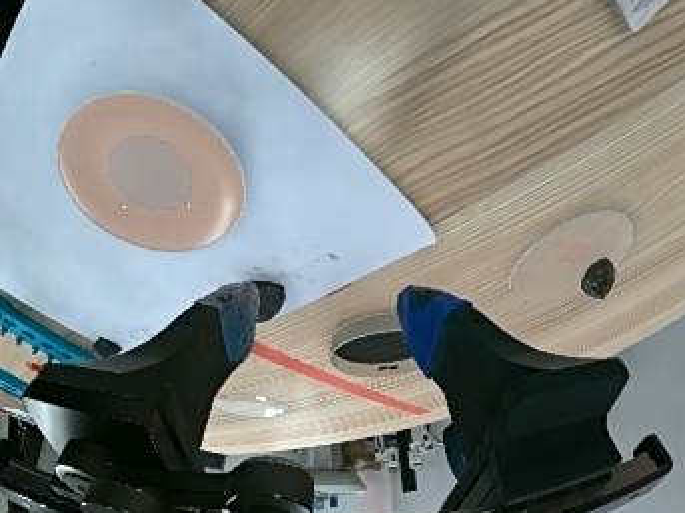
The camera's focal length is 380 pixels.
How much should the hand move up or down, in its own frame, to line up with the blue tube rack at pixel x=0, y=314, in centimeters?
Down by 9.5 centimeters
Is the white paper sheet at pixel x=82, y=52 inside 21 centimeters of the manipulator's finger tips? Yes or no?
Yes
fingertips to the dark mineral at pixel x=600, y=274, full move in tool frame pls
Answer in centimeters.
Right by 17.8 centimeters, down by 2.8 centimeters and forward by 4.6 centimeters
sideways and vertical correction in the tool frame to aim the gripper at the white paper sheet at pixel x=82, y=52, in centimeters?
Left by 9.3 centimeters and up by 9.4 centimeters
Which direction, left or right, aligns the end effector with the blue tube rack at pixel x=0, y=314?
Left
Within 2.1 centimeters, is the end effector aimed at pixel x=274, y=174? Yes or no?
No
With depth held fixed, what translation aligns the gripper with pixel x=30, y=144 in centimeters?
Left by 14.1 centimeters and up by 5.9 centimeters
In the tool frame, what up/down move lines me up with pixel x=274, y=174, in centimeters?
Up by 3.7 centimeters
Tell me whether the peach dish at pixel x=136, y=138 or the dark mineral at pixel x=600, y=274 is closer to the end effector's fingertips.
The peach dish
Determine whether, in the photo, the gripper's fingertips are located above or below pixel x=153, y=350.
Above
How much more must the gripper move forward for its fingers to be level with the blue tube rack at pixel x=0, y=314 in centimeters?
About 7.6 centimeters
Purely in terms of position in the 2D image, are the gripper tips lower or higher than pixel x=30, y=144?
Lower
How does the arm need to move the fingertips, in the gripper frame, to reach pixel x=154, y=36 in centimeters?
Left by 6.1 centimeters, up by 9.5 centimeters and forward by 0.6 centimeters
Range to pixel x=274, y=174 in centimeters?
About 15.8 centimeters
